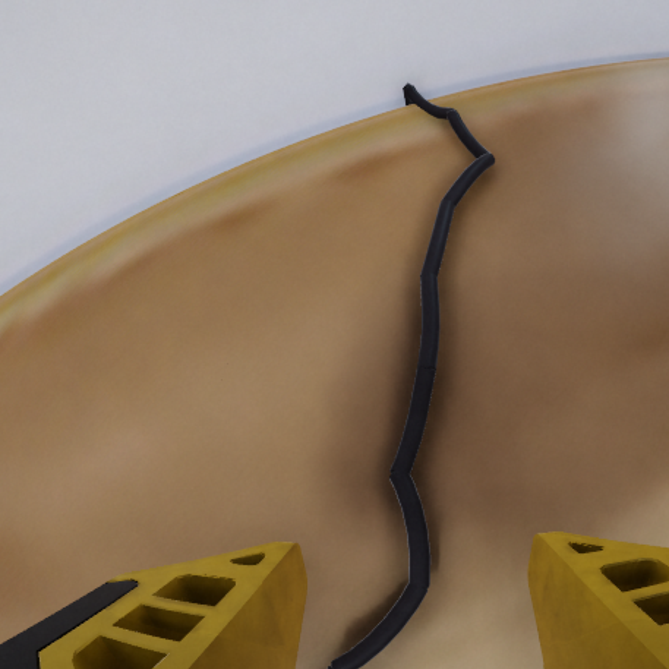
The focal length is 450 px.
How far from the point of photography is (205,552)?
5.29 inches

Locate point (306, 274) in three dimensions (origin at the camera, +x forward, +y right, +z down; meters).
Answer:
(0.172, -0.011, -0.023)

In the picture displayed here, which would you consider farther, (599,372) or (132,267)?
(132,267)

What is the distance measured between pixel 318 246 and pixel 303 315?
31mm

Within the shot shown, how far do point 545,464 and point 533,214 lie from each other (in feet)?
0.33

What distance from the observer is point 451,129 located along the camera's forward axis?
19.4 centimetres

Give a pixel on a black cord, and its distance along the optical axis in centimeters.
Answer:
(409, 494), 12.5 centimeters

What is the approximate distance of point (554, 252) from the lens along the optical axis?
157 mm

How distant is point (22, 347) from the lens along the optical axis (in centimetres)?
18.6

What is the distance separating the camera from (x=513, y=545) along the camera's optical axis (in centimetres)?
11.9

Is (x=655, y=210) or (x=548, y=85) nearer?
(x=655, y=210)

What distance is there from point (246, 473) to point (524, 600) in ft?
0.32

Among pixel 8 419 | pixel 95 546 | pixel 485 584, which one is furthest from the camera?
pixel 8 419

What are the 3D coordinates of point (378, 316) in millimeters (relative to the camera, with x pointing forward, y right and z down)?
(159, 16, -6)

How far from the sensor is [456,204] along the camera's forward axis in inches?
6.55

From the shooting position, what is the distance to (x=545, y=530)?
11.9 cm

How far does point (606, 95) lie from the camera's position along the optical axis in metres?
0.19

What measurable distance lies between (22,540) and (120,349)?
96 millimetres
